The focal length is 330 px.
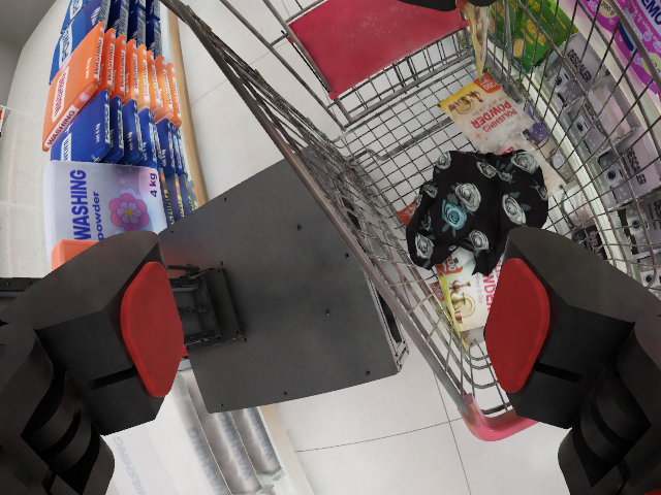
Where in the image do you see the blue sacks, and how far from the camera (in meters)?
(86, 141), 0.818 meters

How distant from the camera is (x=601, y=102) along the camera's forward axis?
39.4 cm

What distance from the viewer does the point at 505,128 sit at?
1.655ft

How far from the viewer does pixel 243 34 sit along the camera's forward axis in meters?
1.344

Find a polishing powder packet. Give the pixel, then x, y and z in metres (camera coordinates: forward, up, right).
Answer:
(485,101), at (0.520, 0.264, 0.280)

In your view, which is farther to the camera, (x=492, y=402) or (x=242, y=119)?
(x=242, y=119)

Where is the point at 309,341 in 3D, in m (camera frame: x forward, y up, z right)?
(0.678, -0.197, -0.044)

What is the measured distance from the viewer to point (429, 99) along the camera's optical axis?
40.68 inches

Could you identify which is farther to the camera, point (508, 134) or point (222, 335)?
point (222, 335)

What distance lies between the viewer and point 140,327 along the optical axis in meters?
0.070

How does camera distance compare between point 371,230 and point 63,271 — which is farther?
point 371,230

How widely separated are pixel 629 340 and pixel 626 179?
16.52 inches

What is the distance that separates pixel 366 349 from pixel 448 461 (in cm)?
68.4

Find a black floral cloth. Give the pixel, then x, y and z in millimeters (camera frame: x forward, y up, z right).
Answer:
(459,203), at (473, 66, 192)

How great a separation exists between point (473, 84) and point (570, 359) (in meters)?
0.625

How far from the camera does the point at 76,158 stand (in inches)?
32.61

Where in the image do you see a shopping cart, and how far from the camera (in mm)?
[392, 32], 446 mm

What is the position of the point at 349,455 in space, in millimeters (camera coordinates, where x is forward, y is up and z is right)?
(1043, -748, 69)

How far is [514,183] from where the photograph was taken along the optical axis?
0.452m

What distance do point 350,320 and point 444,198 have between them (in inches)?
12.11

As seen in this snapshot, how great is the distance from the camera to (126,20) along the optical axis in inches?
44.46
